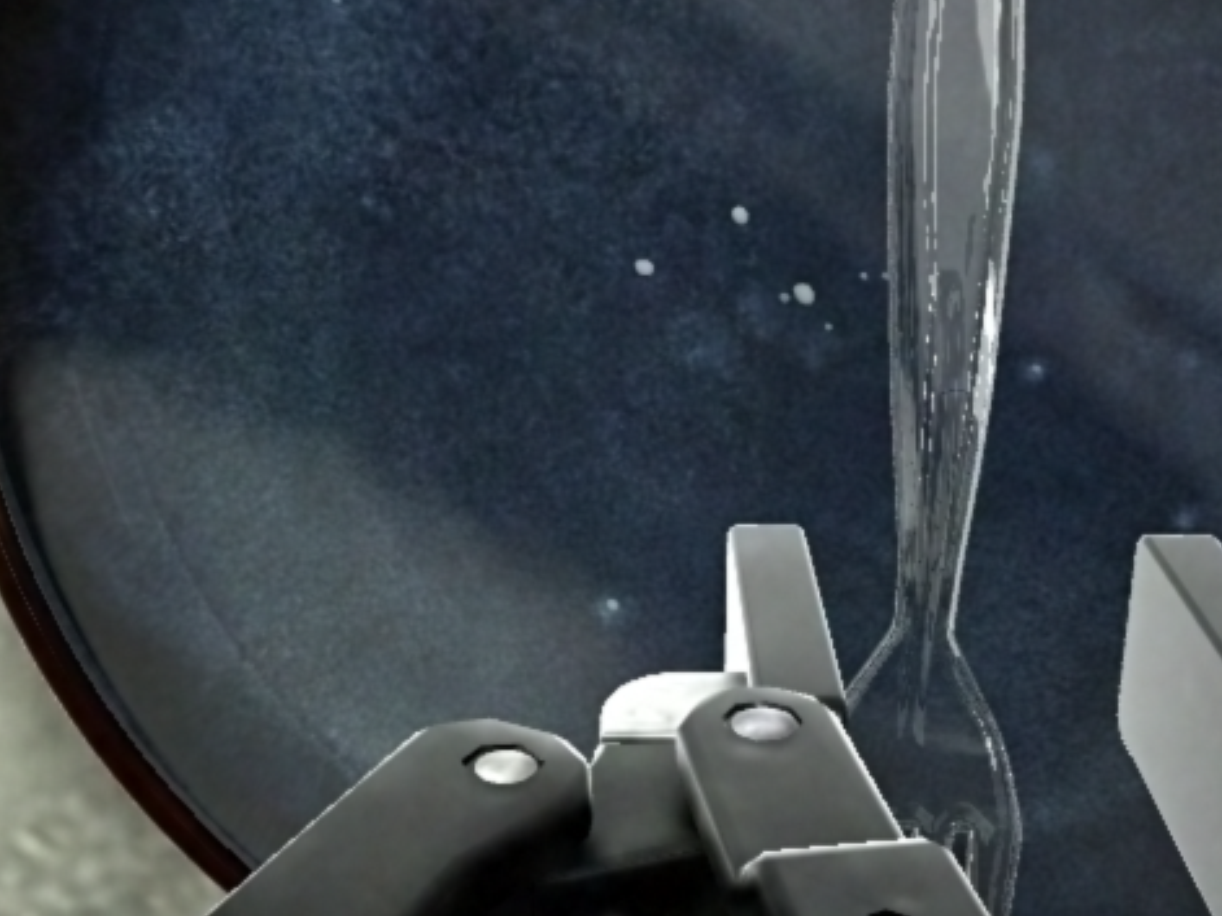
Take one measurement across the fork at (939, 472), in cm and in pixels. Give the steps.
Physical size ~ 2.1 cm
Opposite edges: (933, 573), (945, 394)
Size in the image = sqrt((945 - 933)**2 + (573 - 394)**2) = 179 px
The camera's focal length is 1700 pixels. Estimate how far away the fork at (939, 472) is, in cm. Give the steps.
Distance = focal length * physical size / size in the image = 1700 * 2.1 / 179 = 19.9 cm
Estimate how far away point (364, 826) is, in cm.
10.9
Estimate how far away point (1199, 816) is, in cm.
14.3
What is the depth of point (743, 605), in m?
0.146
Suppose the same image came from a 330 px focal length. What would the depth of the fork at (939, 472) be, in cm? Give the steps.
Distance = focal length * physical size / size in the image = 330 * 2.1 / 179 = 3.9 cm
